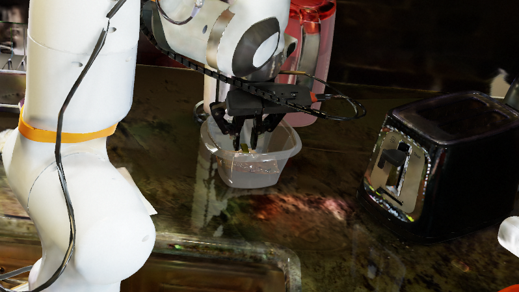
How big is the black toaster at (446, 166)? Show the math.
Actual size ~ 26.2 cm
Edges: (375, 140), (517, 193)
Size in the image = sqrt((517 - 375)**2 + (193 - 140)**2) = 152 px
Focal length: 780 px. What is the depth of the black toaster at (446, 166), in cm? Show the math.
Depth = focal length * actual size / size in the image = 780 * 26.2 / 152 = 134.4 cm
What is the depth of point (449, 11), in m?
1.66
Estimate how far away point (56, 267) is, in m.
0.83
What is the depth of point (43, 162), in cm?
84.3
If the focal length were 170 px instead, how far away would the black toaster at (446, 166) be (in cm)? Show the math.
Depth = focal length * actual size / size in the image = 170 * 26.2 / 152 = 29.3 cm
